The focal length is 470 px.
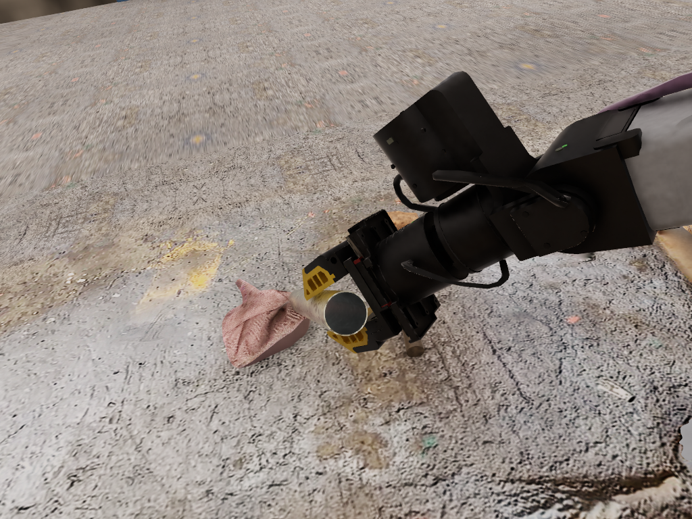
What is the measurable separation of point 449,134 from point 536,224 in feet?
0.260

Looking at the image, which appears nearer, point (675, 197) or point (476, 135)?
point (675, 197)

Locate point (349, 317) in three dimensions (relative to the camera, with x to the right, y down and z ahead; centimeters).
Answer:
(0.3, 5.1, 41.7)

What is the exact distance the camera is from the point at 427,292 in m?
0.361

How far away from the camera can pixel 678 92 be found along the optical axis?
0.248m

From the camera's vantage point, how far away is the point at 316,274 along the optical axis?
0.399 m

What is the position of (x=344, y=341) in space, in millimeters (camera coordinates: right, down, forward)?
(-1, 73, 418)

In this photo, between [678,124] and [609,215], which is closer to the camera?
[678,124]

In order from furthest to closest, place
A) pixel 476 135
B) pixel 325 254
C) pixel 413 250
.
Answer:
pixel 325 254, pixel 413 250, pixel 476 135

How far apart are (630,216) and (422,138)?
126 mm

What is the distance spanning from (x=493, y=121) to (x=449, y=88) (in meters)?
0.039

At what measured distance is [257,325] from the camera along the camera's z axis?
66.1 cm

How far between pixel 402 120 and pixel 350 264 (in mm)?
117

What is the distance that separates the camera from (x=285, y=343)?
0.645 m

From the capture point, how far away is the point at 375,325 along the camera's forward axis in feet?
1.220

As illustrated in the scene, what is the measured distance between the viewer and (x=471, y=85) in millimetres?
301

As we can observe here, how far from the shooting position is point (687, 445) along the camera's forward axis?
47.6 cm
